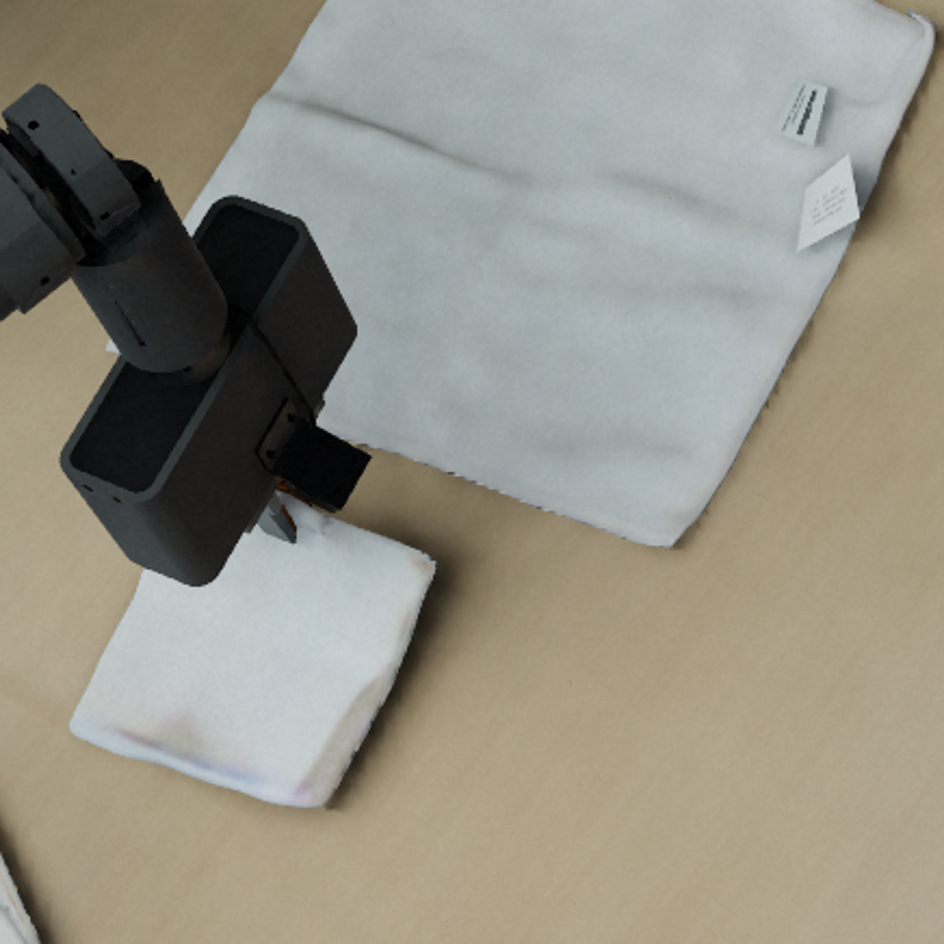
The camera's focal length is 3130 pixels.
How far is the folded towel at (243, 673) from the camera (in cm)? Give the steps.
True size ~ 13.2 cm
Endpoints: (198, 779), (315, 508)
Size in the image = sqrt((315 - 198)**2 + (779 - 508)**2) = 295 px
Depth = focal length * true size / size in the image = 3130 * 13.2 / 295 = 140.1 cm
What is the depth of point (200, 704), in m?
1.40
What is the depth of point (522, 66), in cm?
153.5
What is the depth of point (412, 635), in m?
1.41
